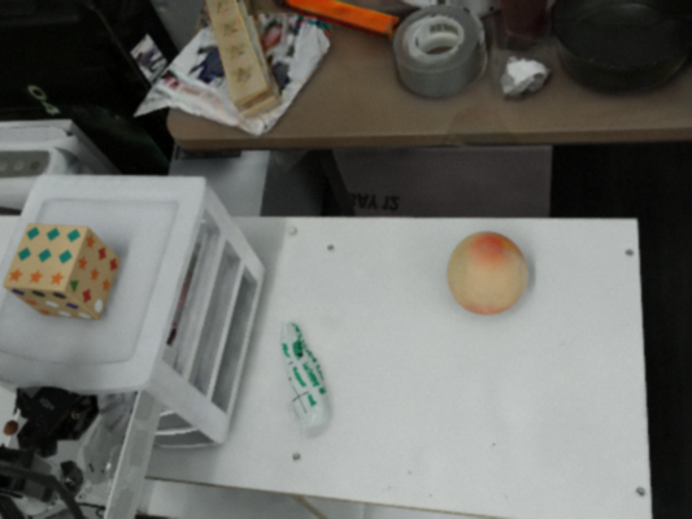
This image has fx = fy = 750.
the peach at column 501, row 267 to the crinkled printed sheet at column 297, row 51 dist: 0.53 metres
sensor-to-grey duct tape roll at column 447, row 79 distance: 0.93 metres
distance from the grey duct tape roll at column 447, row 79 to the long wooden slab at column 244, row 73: 0.27 metres
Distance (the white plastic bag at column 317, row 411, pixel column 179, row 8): 1.30 metres
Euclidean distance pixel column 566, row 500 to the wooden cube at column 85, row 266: 0.44 metres
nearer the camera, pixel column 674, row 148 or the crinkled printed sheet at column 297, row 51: the crinkled printed sheet at column 297, row 51
